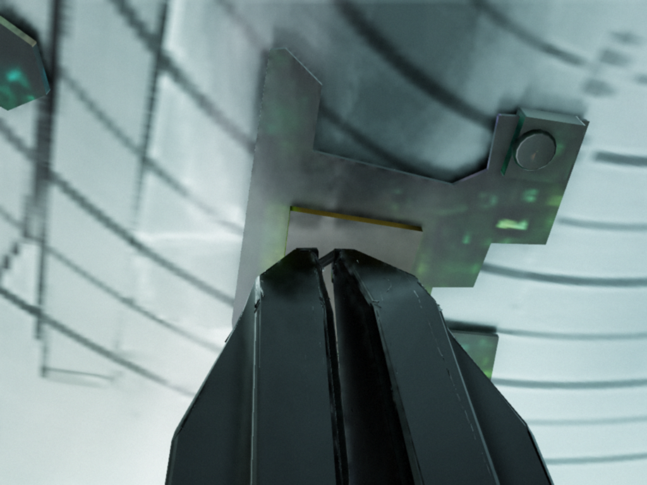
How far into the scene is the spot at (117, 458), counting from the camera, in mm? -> That's 144mm.
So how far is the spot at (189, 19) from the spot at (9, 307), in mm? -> 63mm
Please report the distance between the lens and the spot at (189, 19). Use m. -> Close to 0.093m.
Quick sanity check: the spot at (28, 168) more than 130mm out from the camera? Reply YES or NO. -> NO.
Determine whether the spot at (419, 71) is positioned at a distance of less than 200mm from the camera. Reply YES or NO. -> YES.
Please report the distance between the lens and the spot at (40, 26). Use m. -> The depth is 0.092m.
